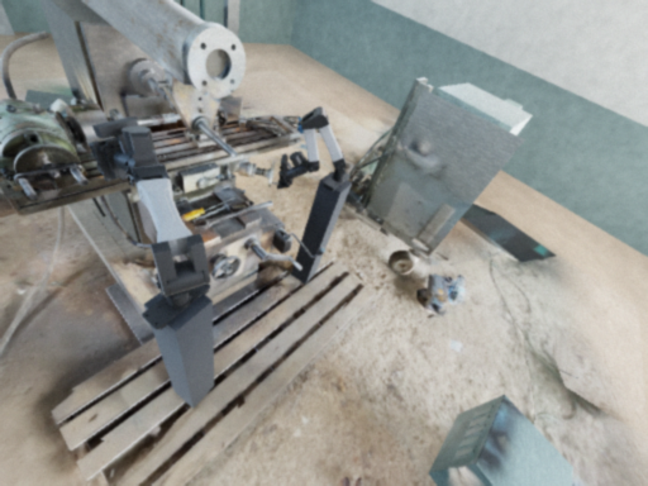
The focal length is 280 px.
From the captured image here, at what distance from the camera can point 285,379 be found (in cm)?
169.4

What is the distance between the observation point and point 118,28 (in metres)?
1.067

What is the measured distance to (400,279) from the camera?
8.452 feet

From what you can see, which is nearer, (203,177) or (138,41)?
(138,41)

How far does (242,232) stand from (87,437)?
1167mm

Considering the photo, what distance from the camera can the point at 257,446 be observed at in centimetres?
148.3

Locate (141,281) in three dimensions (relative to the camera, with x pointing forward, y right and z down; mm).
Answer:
(1756, -1130, 238)

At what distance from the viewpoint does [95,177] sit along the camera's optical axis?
1.030m

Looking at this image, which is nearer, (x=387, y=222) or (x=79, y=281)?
(x=79, y=281)

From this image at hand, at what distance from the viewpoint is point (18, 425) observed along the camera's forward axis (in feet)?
4.285

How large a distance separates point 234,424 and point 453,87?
2.576 m

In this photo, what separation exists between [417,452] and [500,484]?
0.646 metres

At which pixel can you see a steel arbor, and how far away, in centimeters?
[230, 151], 104.4 centimeters

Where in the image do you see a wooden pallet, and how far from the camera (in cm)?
[227,427], 146.3 cm

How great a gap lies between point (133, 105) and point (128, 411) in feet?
4.894

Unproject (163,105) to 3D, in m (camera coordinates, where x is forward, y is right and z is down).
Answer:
(1.395, -0.786, -0.674)

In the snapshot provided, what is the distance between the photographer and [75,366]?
1.511 metres

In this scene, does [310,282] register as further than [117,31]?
Yes

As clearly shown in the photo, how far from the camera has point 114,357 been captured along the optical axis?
5.194ft
